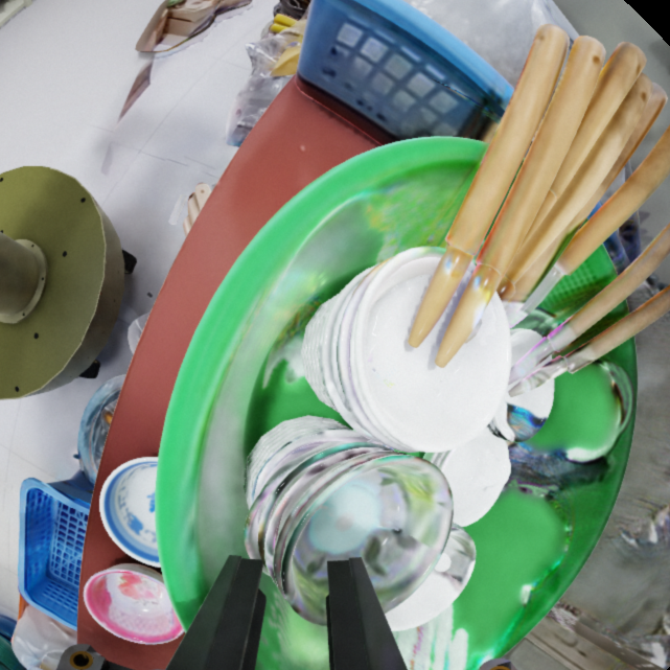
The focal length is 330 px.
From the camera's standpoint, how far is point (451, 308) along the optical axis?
15.9 centimetres

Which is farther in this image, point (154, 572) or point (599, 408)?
point (599, 408)

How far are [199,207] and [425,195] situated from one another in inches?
21.08

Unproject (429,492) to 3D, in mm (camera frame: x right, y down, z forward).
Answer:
(45, 72, 135)

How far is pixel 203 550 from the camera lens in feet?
0.28

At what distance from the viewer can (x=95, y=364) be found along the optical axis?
0.73 metres

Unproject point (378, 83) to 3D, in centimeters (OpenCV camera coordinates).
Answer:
(3.9, -20.3, 20.9)

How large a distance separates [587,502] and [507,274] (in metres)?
0.23

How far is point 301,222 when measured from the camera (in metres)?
0.09

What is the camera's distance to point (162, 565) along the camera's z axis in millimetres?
71

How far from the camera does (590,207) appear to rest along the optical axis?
0.14 m

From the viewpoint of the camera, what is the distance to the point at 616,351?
20.1cm

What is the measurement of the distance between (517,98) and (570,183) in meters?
0.05

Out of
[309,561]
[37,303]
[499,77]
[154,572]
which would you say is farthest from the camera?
[37,303]

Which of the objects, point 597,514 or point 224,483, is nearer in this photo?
point 224,483

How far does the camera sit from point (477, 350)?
165 millimetres

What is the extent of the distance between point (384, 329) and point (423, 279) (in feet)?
0.10
